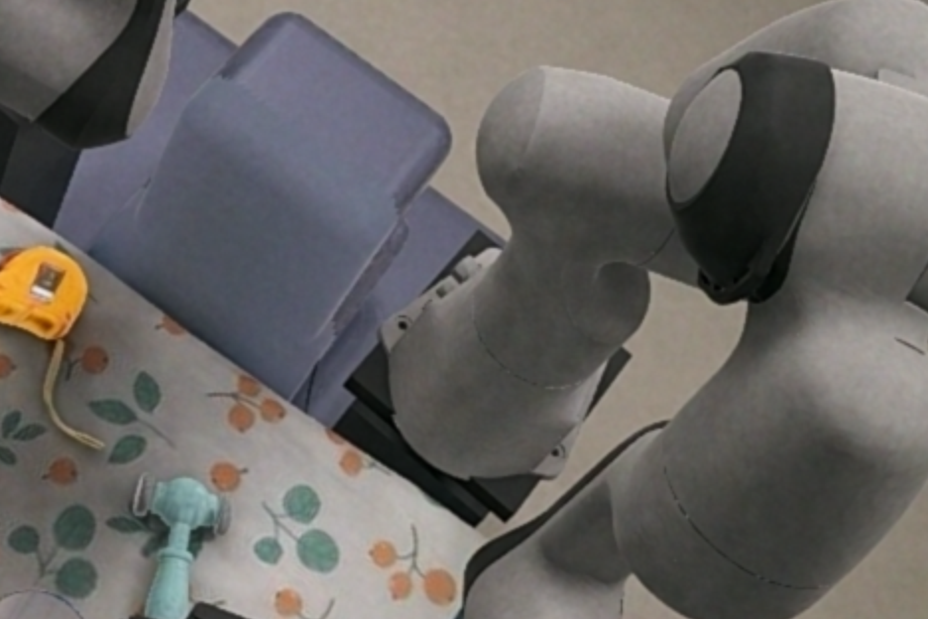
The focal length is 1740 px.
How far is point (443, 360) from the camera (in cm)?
133.7
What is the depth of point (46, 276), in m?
1.342
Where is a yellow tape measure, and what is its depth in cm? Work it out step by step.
Position in the image: (34, 296)
Edge pixels: (20, 327), (45, 248)
Apparent size = √((45 - 20)² + (327 - 248)²) = 83 px
True size ≈ 6.6 cm
Distance from the camera = focal length × true size / apparent size = 1740 × 6.6 / 83 = 138.4 cm
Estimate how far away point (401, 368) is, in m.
1.391
